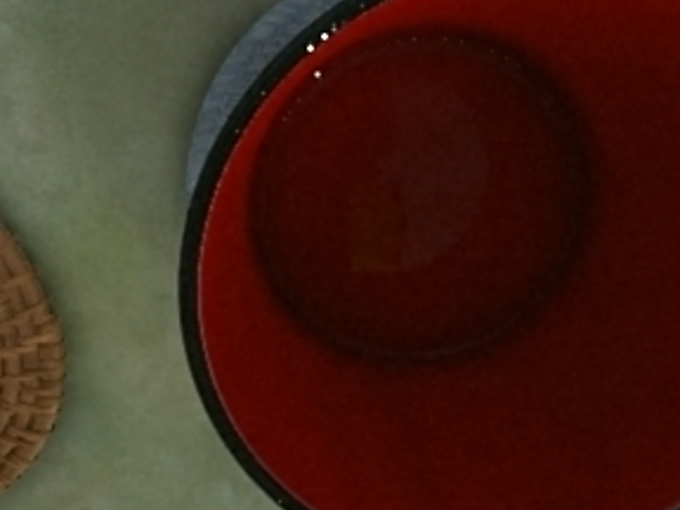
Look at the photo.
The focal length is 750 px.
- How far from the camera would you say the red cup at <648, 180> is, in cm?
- Estimated at 15.3 cm.
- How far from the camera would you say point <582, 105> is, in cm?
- It's about 17.0 cm away.
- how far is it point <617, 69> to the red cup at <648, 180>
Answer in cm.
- Close to 2.4 cm.
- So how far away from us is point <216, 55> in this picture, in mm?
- Estimated at 182 mm.
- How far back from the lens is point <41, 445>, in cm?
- Point <41, 445> sits about 19.5 cm away.
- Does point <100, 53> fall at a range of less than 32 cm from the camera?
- yes
